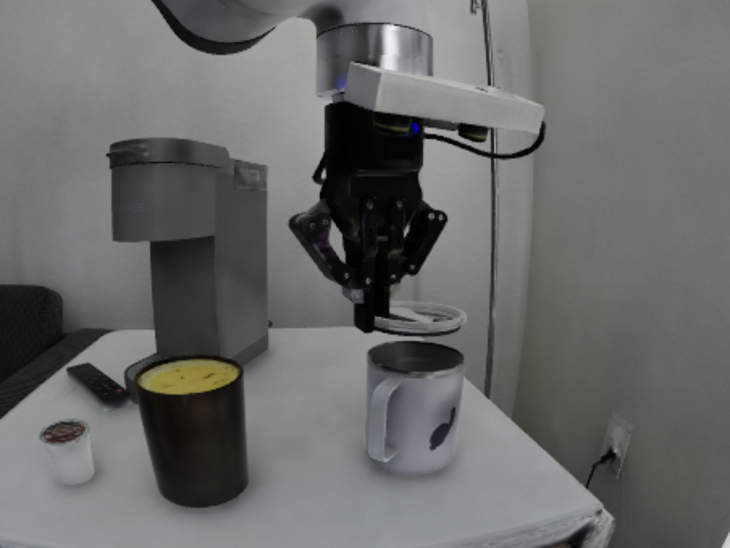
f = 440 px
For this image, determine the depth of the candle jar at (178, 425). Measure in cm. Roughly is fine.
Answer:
27 centimetres.
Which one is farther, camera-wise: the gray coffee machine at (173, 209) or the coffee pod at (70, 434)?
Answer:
The gray coffee machine.
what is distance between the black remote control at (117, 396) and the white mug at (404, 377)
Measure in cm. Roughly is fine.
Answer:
34 centimetres.
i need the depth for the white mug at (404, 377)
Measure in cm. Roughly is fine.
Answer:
34 centimetres.
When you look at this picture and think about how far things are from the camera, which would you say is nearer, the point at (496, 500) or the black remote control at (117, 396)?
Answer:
The point at (496, 500).
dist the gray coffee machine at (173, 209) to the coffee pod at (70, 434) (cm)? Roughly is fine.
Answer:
25 centimetres.
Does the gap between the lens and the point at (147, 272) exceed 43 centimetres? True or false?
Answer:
True.
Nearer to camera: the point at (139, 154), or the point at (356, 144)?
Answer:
The point at (356, 144).
